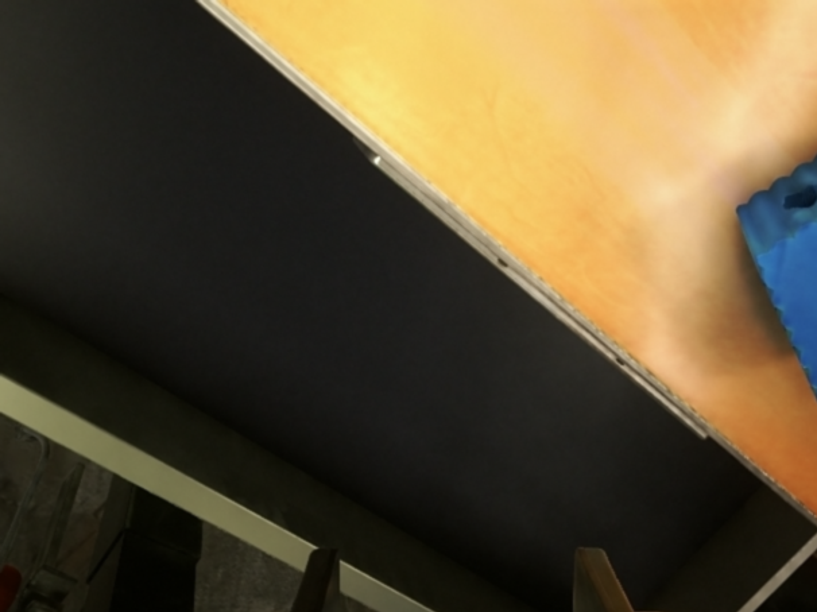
fingertip-to-pixel (542, 69) displacement: 0.022 metres to the right, 0.130 metres up and 0.021 metres forward
pixel (704, 359) forward distance from tips along the gripper's axis: 0.051 metres
TCP correction for pixel (704, 359): 0.080 metres to the right and 0.044 metres up
pixel (541, 357) left/right of gripper: right
pixel (541, 357) depth along approach from the fingertips: 0.275 metres
